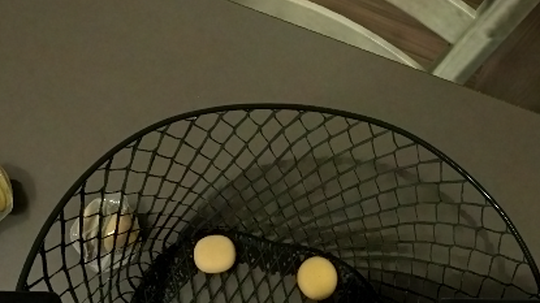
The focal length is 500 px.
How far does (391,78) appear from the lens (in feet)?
1.208

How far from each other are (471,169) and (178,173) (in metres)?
0.197

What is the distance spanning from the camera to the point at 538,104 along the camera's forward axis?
0.955 metres

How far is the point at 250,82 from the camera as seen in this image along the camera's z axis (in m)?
0.352

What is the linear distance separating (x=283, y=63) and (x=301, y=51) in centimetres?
1.8

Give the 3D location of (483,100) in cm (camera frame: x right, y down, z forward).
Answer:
(15.7, -3.7, 36.9)

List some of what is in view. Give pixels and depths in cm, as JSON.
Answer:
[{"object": "pale yellow candy", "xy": [207, 254], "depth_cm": 28.0}]

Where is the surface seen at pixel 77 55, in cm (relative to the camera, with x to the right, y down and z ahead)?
(-13.1, -6.5, 34.5)

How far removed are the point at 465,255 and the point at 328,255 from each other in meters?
0.089

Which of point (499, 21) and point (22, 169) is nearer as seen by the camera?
point (22, 169)

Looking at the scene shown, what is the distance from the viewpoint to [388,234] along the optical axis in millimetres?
313

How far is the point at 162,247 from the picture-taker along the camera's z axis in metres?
0.284

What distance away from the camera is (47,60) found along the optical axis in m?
0.340

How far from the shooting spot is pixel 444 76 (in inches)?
22.42

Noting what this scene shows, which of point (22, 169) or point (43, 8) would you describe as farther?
point (43, 8)

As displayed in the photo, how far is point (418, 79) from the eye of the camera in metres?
0.371

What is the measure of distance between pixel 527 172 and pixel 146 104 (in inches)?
10.43
